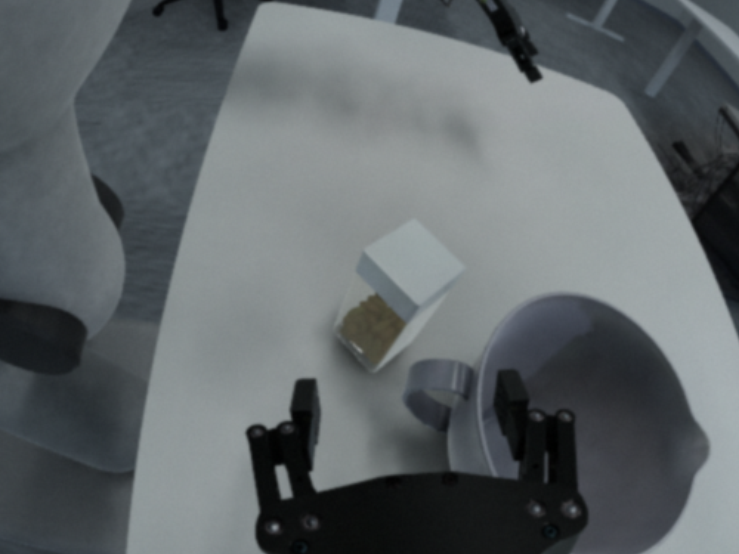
The white lid at <419, 277> appears at a camera distance of 0.334 m.
In this photo, of the spot at <612, 420> and the spot at <55, 271>, the one closer to the camera is the spot at <55, 271>.
In terms of distance to the camera, between the spot at <272, 491> and the spot at <18, 383> the larger belongs to the spot at <18, 383>.
